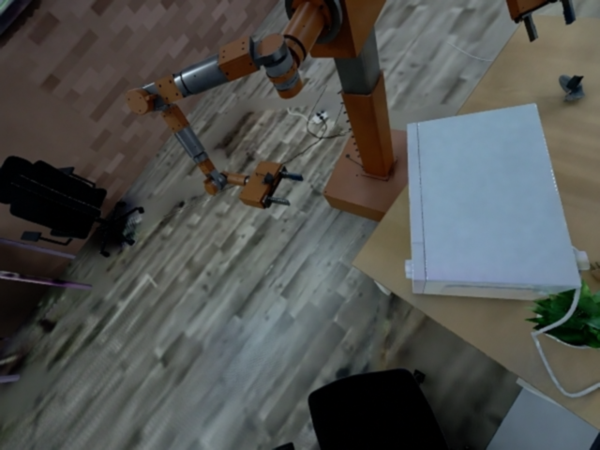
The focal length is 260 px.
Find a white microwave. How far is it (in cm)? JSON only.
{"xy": [463, 227], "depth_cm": 62.6}
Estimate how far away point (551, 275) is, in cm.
53.5
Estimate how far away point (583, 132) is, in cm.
83.7
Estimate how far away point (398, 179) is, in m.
1.56
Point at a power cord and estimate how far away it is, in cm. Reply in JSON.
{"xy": [576, 299], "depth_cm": 53.0}
